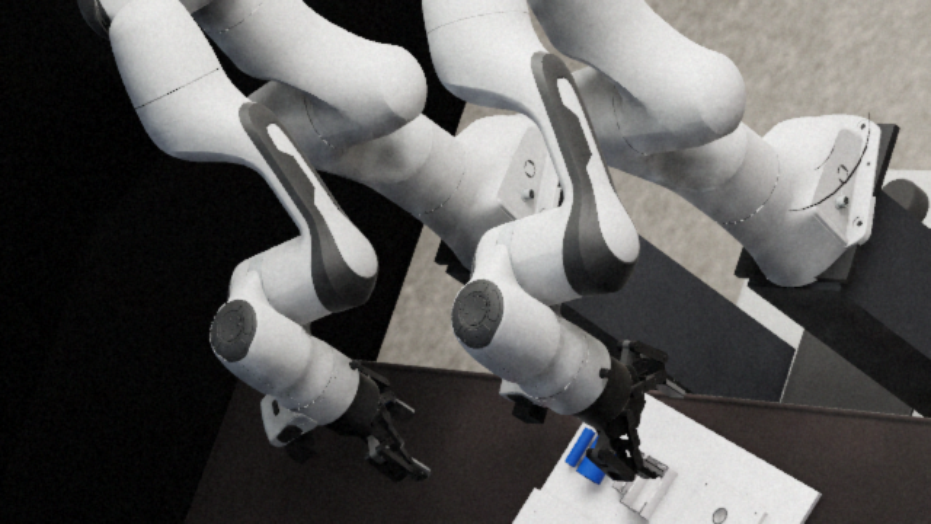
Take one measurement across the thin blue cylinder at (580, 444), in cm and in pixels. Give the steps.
Actual size ≈ 5.1 cm
Opposite edges: (568, 465), (590, 429)
Size in the image = √((590 - 568)² + (465 - 429)²) = 42 px
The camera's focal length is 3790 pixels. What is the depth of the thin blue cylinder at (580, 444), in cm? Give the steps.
Depth = focal length · actual size / size in the image = 3790 · 5.1 / 42 = 460.2 cm
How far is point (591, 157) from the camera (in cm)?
391.0
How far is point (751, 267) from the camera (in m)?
4.528
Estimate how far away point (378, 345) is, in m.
6.044
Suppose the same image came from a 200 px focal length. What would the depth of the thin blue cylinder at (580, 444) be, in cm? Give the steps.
Depth = focal length · actual size / size in the image = 200 · 5.1 / 42 = 24.3 cm
